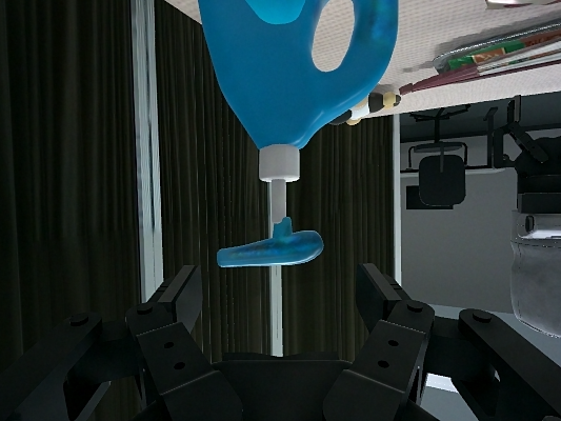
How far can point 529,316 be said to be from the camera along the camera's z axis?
45.1cm

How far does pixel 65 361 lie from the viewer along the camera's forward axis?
0.271 feet

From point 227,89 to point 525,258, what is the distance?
0.48 m

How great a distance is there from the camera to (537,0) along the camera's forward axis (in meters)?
0.36

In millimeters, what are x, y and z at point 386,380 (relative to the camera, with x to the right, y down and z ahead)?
(23, 36, 68)

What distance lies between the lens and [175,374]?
0.228 feet

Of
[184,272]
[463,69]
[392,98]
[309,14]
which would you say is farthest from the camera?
[392,98]

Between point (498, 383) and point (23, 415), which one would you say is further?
point (498, 383)

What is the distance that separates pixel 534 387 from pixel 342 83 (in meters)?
0.17

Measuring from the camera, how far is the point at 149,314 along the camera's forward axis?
10.3 cm

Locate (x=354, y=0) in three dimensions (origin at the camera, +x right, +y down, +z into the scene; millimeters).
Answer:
(50, -144, 218)

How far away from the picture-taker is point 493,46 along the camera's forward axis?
54.9 centimetres

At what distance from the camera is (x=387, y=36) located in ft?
0.66

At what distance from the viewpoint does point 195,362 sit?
0.07m

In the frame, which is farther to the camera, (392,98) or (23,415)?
(392,98)

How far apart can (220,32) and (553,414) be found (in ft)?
0.69

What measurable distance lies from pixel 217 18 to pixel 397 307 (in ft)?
0.59
